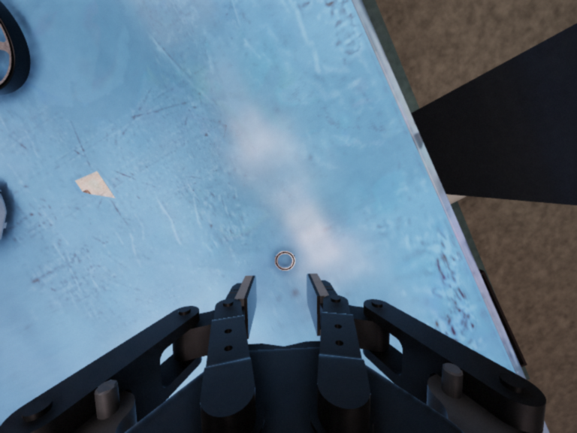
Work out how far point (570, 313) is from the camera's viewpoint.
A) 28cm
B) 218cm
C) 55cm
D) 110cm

D) 110cm

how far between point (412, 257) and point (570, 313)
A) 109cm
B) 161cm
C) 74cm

B) 161cm

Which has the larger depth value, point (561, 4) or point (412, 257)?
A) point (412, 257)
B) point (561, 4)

B) point (561, 4)

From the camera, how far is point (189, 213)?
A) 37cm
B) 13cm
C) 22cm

C) 22cm

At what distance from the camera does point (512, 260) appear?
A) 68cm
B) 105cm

B) 105cm

